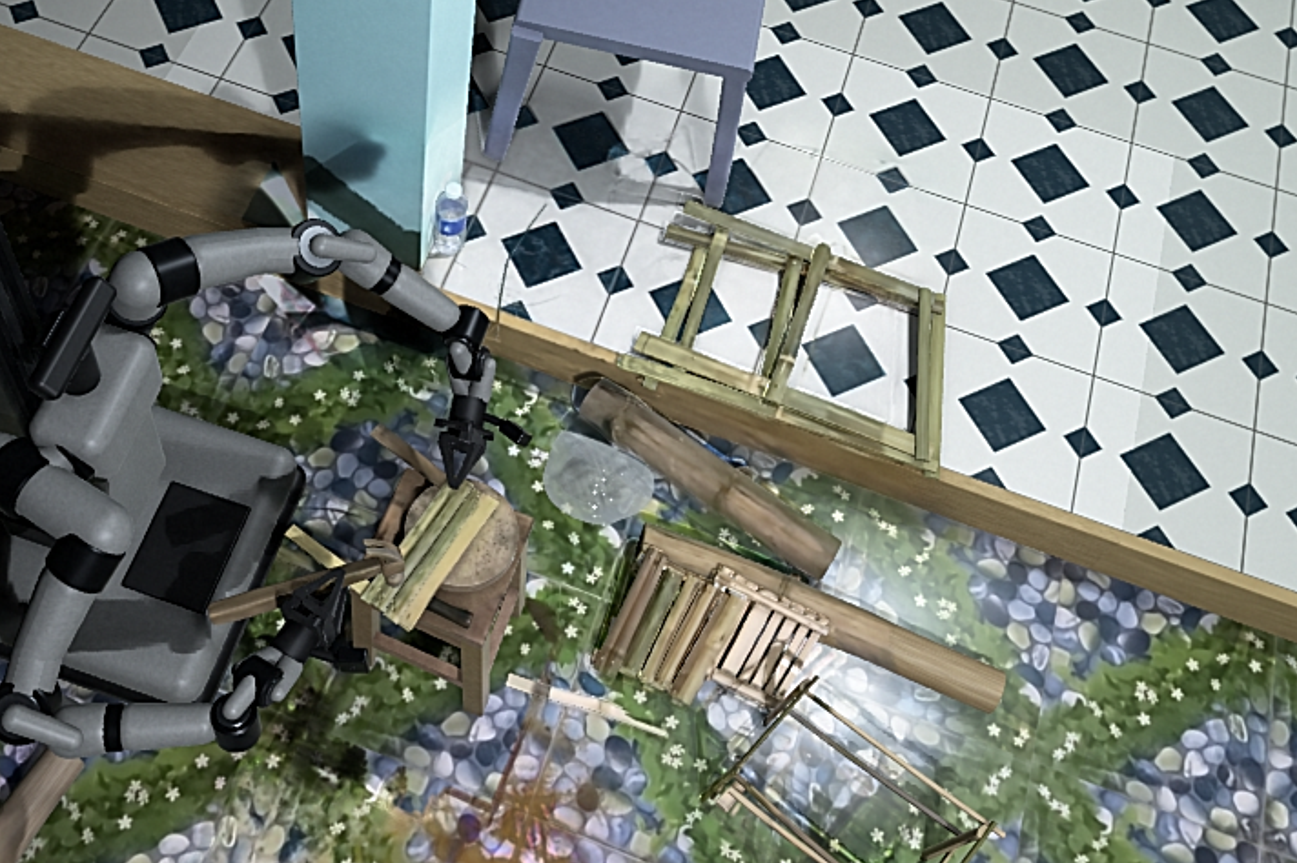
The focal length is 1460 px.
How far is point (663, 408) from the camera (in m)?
2.826
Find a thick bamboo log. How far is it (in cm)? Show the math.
Location: (627, 423)
Endpoints: (588, 393), (833, 559)
Size in pixels = sqrt((833 - 588)^2 + (559 - 393)^2) = 296 px
Actual size: about 53.9 cm
Depth = focal length * actual size / size in pixels = 1460 * 53.9 / 296 = 265.9 cm
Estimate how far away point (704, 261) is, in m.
2.889
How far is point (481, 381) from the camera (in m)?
2.296
